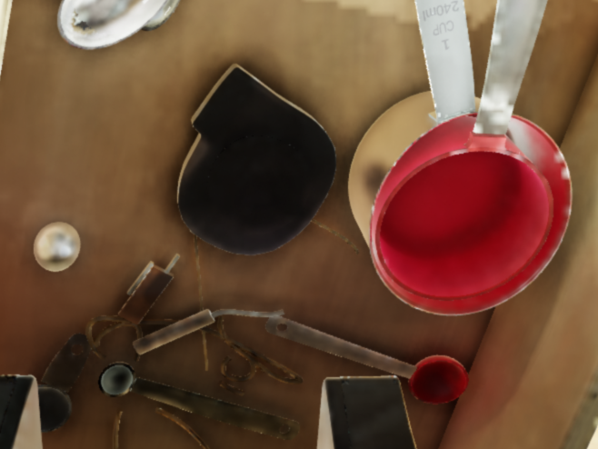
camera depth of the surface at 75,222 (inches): 17.8
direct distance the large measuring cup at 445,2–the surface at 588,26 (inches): 3.6
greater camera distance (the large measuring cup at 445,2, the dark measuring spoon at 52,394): dark measuring spoon
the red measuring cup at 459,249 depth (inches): 19.1
